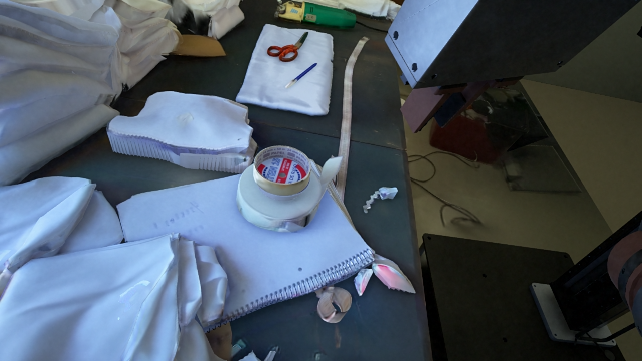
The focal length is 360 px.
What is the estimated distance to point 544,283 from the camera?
112.2 cm

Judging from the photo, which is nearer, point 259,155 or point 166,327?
point 166,327

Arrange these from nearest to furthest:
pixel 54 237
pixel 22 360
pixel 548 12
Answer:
pixel 548 12 → pixel 22 360 → pixel 54 237

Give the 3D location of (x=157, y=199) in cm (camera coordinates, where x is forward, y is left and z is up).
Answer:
(50.7, 23.1, -2.7)

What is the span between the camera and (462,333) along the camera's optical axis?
959 mm

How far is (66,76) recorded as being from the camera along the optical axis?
533 mm

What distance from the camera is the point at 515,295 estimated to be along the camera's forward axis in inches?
42.23

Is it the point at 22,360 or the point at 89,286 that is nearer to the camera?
the point at 22,360

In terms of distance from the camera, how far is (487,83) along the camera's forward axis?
273mm

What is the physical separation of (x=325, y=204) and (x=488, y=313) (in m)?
0.743

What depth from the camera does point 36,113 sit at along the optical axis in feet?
1.646

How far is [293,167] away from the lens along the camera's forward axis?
52.8 cm

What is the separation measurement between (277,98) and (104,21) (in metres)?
0.327

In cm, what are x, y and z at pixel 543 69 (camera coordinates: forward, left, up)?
(26.7, -16.7, 8.3)

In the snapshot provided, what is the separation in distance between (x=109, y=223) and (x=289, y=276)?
0.789 ft

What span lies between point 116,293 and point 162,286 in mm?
48

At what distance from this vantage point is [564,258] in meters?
1.208
